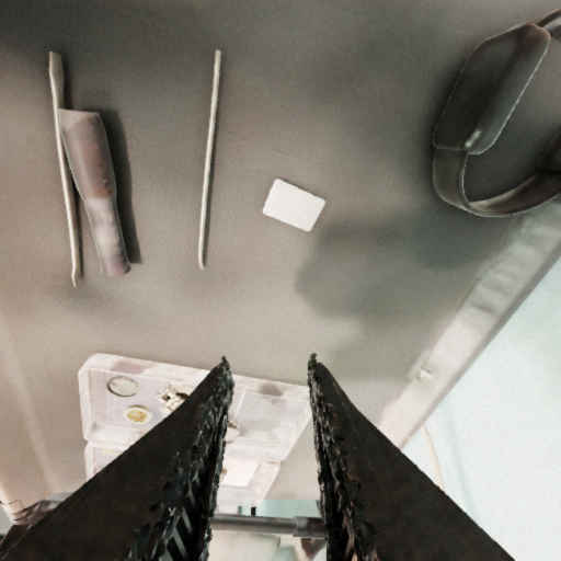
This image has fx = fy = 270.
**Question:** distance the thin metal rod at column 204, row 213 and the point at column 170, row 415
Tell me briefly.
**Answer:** ~10.1 cm

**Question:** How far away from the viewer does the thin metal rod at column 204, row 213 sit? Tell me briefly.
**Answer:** Close to 14.3 cm.

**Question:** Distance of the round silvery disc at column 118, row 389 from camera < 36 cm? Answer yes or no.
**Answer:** yes

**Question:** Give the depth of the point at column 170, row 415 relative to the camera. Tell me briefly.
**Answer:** I'd estimate 7.3 cm.

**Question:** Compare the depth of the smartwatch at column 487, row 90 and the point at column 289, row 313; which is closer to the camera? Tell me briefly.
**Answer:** Closer: the smartwatch at column 487, row 90

